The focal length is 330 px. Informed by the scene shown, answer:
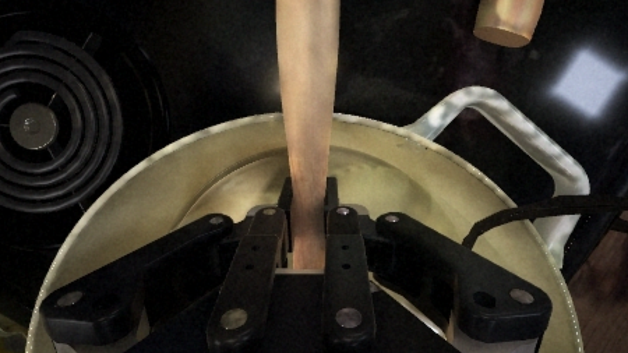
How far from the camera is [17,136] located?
0.254 meters

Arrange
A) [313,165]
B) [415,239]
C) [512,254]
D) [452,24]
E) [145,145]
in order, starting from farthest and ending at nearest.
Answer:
[145,145]
[452,24]
[512,254]
[313,165]
[415,239]

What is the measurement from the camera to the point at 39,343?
148 mm

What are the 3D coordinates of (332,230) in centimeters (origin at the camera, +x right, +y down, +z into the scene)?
(0.7, 1.9, 11.6)

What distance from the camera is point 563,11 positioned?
24.6 cm

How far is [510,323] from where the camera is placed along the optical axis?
79mm

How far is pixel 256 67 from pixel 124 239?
15.0 cm

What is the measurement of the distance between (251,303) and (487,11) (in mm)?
206

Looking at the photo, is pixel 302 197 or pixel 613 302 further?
pixel 613 302

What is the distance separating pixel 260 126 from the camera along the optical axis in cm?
14.5

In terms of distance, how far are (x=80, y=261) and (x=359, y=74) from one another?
209 mm

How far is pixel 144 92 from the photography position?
0.269 meters

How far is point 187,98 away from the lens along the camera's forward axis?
259 mm

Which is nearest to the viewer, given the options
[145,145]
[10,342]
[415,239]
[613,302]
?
[415,239]

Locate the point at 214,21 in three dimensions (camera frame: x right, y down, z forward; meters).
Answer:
(-0.076, -0.119, 0.254)

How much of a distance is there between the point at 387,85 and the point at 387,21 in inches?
1.93

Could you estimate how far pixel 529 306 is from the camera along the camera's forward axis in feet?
0.266

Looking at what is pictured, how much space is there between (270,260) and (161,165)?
80 mm

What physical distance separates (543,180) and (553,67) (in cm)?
8.8

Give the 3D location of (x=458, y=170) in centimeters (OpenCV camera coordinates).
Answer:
(6.4, -0.3, 14.6)

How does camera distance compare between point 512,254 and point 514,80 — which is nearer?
point 512,254

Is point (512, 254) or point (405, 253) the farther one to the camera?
point (512, 254)

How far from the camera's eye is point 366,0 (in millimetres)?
250
